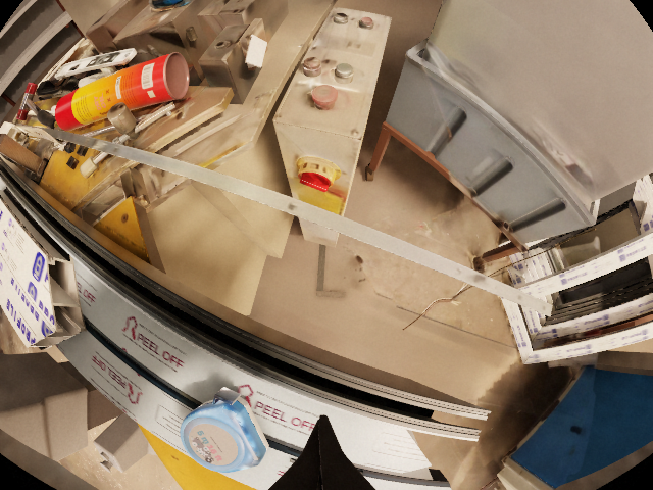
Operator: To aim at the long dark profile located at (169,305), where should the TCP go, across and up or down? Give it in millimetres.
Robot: Left: 138 mm and up: 11 mm.
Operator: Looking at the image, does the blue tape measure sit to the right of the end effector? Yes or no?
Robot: No.
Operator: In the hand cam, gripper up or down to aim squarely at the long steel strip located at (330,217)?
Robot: Up.
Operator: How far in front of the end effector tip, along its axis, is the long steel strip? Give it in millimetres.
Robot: 154 mm.
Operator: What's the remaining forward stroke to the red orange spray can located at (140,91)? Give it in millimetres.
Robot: 181 mm.
